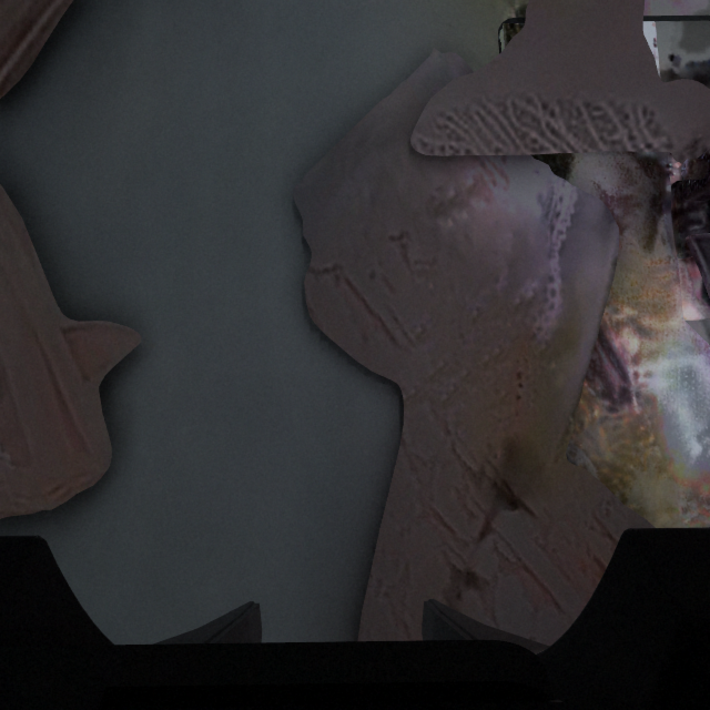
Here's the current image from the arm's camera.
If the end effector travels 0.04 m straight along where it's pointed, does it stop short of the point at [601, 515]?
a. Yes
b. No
a
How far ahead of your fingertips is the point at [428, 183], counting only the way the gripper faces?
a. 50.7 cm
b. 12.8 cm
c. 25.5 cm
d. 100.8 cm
b
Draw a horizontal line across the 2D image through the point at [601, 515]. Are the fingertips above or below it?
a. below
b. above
a
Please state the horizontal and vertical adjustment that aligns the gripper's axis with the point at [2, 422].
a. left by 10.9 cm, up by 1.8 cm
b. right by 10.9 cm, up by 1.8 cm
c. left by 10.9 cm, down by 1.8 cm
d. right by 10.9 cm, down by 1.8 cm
a
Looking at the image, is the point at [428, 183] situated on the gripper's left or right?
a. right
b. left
a
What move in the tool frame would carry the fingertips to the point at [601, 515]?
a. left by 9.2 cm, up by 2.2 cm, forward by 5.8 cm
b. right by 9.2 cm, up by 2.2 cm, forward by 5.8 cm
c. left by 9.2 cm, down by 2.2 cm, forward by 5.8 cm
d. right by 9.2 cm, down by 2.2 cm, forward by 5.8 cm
d
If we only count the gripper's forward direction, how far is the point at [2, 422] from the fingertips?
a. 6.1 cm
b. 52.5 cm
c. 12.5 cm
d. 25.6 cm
a
